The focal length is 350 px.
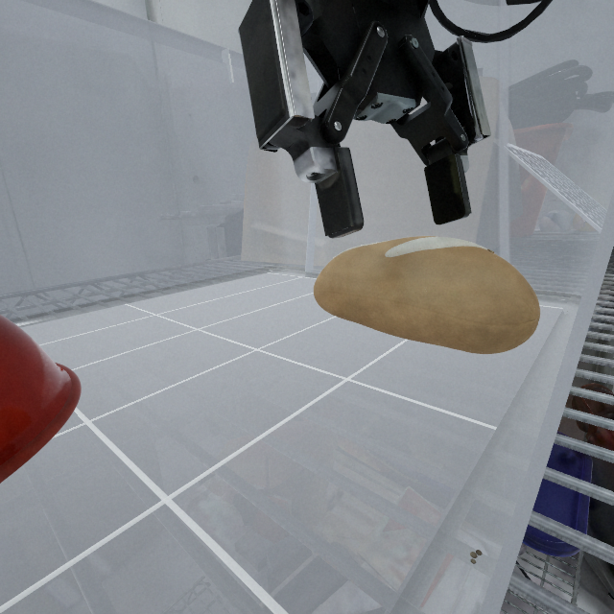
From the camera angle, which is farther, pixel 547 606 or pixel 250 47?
pixel 250 47

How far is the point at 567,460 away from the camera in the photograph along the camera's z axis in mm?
613

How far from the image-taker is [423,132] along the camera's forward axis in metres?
0.21

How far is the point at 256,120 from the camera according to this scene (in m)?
0.16

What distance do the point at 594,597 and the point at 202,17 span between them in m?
1.80

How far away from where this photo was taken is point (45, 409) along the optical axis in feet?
0.41

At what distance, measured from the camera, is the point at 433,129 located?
7.94 inches

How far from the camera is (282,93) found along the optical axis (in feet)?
0.45

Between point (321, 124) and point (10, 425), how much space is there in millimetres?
161

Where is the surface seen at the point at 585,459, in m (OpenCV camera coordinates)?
(0.495, 0.270, 0.614)

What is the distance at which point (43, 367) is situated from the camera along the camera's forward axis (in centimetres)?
13.8

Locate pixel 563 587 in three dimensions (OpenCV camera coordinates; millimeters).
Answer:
(539, 590, 726)

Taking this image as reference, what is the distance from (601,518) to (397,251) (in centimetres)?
82.9

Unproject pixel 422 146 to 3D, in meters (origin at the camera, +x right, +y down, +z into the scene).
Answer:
(0.071, -0.099, 0.213)

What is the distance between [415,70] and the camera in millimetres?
182

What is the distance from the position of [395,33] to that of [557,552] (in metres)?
0.61

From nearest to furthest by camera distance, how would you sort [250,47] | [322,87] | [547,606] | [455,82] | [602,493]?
[547,606] < [602,493] < [250,47] < [322,87] < [455,82]

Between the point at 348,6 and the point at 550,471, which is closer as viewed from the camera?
the point at 550,471

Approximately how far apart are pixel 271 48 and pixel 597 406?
0.94 meters

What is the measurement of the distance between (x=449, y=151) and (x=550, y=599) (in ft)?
0.68

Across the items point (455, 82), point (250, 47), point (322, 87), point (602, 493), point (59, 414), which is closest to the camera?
point (602, 493)

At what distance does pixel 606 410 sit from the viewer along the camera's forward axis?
2.433 ft

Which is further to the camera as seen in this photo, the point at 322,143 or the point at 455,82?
the point at 455,82
